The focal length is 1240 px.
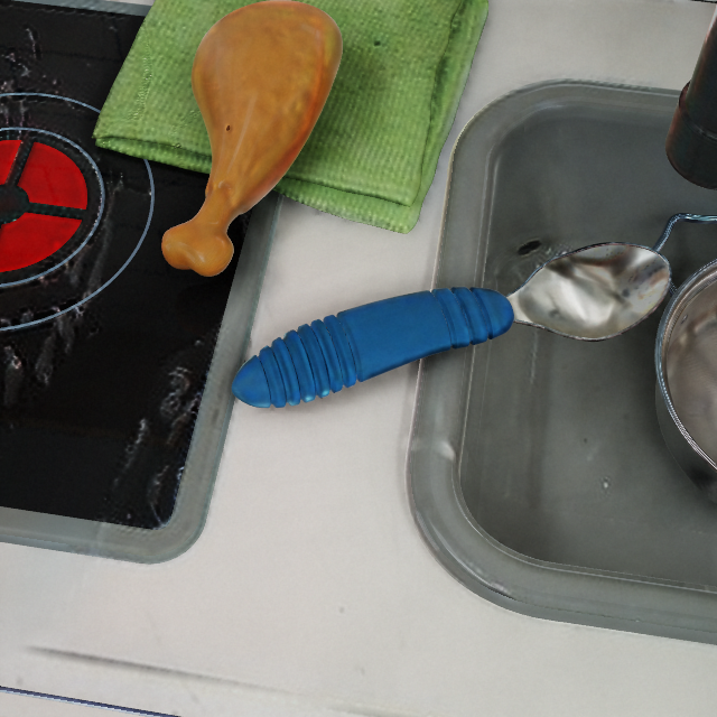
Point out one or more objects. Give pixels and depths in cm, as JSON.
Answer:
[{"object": "drumstick", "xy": [258, 72], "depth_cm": 35.4}, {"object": "blue handled spoon", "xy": [626, 286], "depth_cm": 36.7}]

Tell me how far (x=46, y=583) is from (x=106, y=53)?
183 mm

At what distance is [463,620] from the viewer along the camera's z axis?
12.31 inches

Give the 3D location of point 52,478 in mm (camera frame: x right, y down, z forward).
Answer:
(-81, 32, 328)

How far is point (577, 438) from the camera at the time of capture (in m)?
0.408

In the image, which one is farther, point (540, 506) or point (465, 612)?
point (540, 506)

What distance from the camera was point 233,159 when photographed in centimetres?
35.1

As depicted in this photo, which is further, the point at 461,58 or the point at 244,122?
the point at 461,58

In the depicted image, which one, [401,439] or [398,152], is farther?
[398,152]

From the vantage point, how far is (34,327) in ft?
1.157

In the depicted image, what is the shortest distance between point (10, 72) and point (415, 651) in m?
0.231

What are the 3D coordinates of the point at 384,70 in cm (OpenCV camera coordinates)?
(0.9, -9.4, 40.2)

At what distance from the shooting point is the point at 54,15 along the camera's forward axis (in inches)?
16.46

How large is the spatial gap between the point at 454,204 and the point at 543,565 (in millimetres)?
118

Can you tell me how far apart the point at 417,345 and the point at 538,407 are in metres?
0.092

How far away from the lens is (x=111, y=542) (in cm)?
31.8

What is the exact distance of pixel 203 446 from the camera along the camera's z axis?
0.333 metres

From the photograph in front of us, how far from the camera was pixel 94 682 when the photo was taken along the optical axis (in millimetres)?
304
